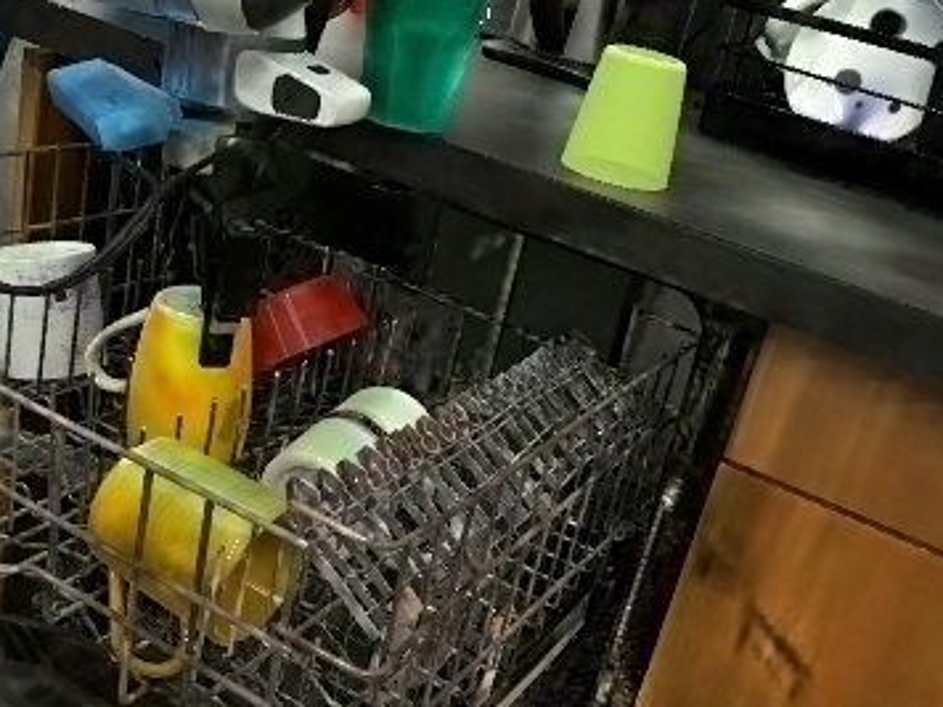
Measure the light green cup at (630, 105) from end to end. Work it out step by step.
Real size ≈ 9.5 cm
Endpoints: (611, 184), (645, 48)
Size in the image = √((645 − 611)² + (184 − 48)²) = 140 px
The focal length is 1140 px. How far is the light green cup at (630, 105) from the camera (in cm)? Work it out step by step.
Depth = focal length × real size / size in the image = 1140 × 9.5 / 140 = 77.4 cm
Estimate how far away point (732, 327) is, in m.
0.77
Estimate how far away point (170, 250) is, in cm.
80.2
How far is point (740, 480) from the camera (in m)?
0.77
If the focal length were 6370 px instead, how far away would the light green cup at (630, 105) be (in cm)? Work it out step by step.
Depth = focal length × real size / size in the image = 6370 × 9.5 / 140 = 432.2 cm
